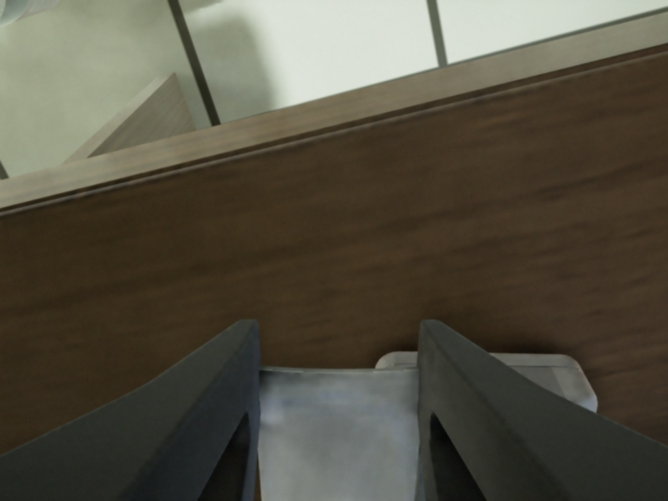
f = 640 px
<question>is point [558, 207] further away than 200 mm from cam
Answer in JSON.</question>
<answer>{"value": false}</answer>
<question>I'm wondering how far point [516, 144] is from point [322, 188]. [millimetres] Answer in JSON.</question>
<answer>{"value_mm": 37}</answer>
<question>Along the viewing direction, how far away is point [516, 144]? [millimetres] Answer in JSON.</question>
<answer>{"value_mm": 118}</answer>
